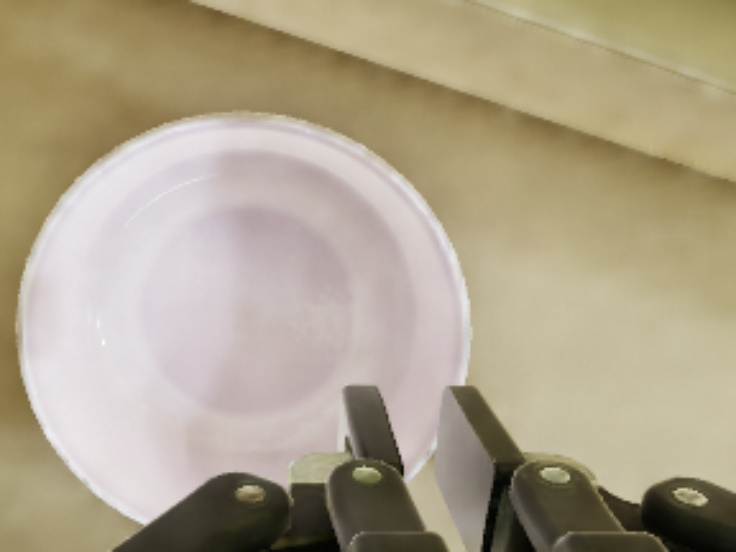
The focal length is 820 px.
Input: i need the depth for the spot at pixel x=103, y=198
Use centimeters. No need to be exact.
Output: ~21 centimeters
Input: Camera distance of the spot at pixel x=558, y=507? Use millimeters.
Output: ~119 millimeters
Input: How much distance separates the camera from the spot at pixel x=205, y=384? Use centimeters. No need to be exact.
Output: ~25 centimeters
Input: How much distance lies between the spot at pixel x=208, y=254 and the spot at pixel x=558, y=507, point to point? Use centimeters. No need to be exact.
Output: ~15 centimeters
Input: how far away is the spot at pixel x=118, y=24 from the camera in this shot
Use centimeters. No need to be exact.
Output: ~23 centimeters
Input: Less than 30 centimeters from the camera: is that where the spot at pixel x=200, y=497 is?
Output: Yes
